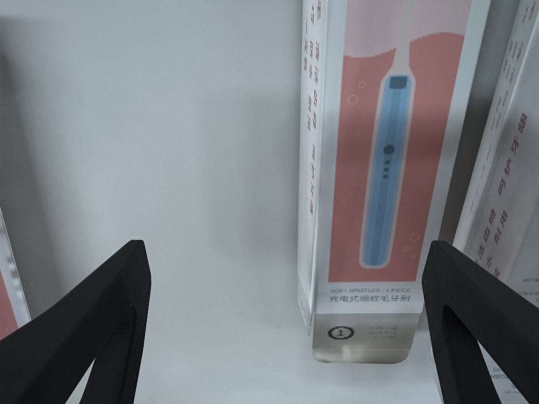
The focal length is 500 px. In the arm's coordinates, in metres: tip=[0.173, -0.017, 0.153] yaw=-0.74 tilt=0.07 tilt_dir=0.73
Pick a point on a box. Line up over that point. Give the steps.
Box: at (527, 35)
Spot straight below the gripper: (278, 106)
Gap right in the picture ≈ 0.077 m
Gap up in the picture ≈ 0.033 m
Picture right, in the arm's axes = (cos(yaw), sin(yaw)) = (cos(-0.74), sin(-0.74)) = (0.738, -0.674)
Picture up, in the arm's axes = (-sin(yaw), cos(yaw)) = (0.674, 0.738)
Move = gap right * picture right + gap up * picture up = 0.077 * (0.738, -0.674) + 0.033 * (0.674, 0.738) = (0.079, -0.028) m
Target = tip + move = (0.173, -0.017) + (0.079, -0.028) = (0.252, -0.045) m
Distance to move = sqrt(0.079^2 + (-0.028)^2) = 0.084 m
Lined up already (within 0.02 m)? 0.084 >= 0.02, so no
